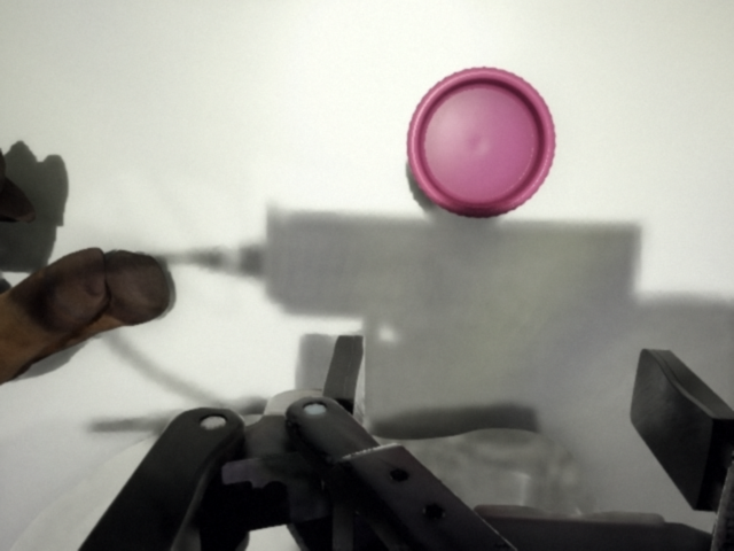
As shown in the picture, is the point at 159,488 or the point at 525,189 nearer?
the point at 159,488

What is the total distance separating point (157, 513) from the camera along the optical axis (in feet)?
0.286

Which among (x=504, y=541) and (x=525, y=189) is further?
(x=525, y=189)

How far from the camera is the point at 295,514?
0.376 feet

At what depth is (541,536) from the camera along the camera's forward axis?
8.8 cm

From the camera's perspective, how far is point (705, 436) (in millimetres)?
124

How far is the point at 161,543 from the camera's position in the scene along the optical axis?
82 mm

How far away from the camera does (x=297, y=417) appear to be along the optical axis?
112mm

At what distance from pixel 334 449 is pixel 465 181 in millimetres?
135

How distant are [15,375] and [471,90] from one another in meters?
0.210

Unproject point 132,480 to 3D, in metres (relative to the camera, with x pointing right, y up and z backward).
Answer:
(-0.037, -0.032, -0.094)

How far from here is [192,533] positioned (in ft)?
0.298

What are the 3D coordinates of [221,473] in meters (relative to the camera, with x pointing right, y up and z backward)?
(-0.026, -0.035, -0.107)

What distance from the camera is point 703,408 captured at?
12.6 centimetres

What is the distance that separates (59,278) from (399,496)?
199 millimetres

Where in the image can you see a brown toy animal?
(43, 319)

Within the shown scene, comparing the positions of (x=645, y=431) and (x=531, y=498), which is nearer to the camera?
(x=645, y=431)

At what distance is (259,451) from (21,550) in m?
0.216
